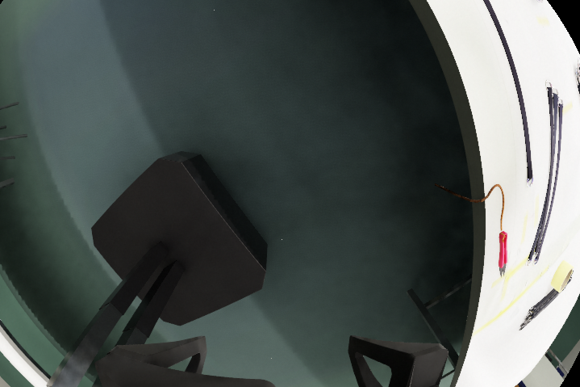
how far forward along the tool axis is the black strap @ x=522, y=110 relative to the finger tips
Reply in plain English. -> Around 3.8 cm to go.
the 3d offset from hand to the spot at x=493, y=53 in hand frame
Reply in plain English. -> Go 29.1 cm right, 29.9 cm up and 1.7 cm forward.
The spot at x=503, y=82: still ahead of the fingertips after they advance 7 cm in the direction they face? (yes/no) -> no
How far does the arm still need to advance before the fingertips are even with the spot at x=492, y=142? Reply in plain English. -> 6.2 cm ahead.
Which way, and how far, should the hand shift sideways to be centered on the black strap @ x=522, y=110? Reply in plain English. -> For the black strap @ x=522, y=110: 36.6 cm right.
Horizontal and vertical move so the jaws point at the spot at x=503, y=82? Reply in plain English. -> Go 31.3 cm right and 26.5 cm up.
The spot at x=492, y=142 is the target. How far do I shift sideways and vertically to align? Reply in plain English. -> Go 28.7 cm right and 18.1 cm up.
